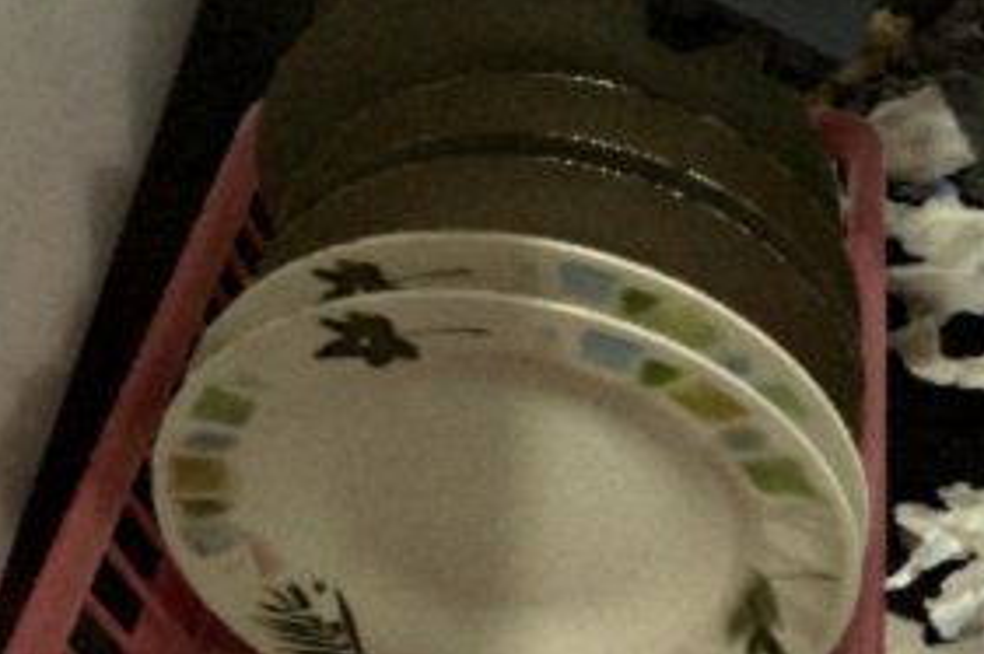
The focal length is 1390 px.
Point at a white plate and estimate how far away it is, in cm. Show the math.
Pixel: (425, 435)
Edge pixels: (164, 417), (854, 614)
Size in pixels = √((854 - 164)² + (614 - 417)²) = 718 px
Physical size ≈ 24.3 cm
Depth = focal length × physical size / size in pixels = 1390 × 24.3 / 718 = 47.0 cm
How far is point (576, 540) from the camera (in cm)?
50.7
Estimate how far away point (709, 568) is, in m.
0.49
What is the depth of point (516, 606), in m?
0.54
